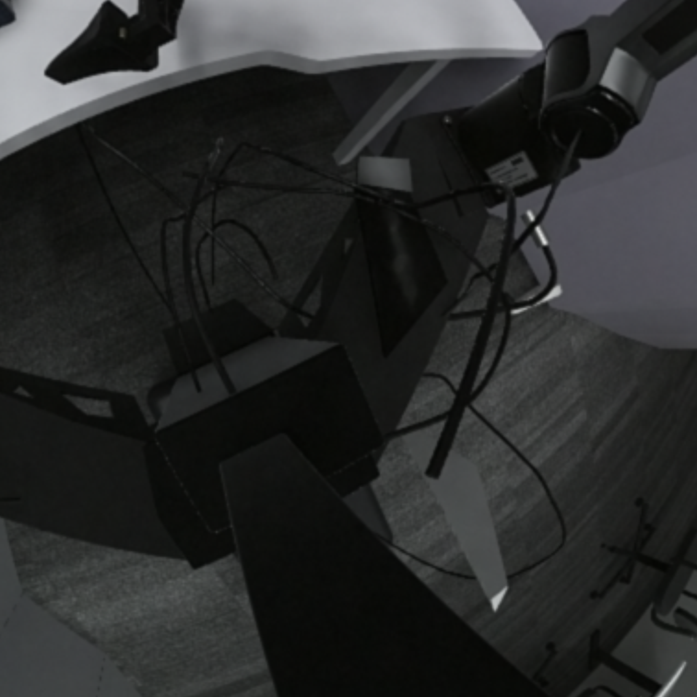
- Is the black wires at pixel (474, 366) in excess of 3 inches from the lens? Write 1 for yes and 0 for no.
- 1
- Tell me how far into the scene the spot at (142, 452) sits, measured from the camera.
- Approximately 12.6 inches
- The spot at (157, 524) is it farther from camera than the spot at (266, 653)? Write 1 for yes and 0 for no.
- 1
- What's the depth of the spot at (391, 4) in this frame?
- Approximately 13.0 inches
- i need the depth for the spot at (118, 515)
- Approximately 11.7 inches
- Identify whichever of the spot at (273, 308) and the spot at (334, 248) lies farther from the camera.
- The spot at (273, 308)
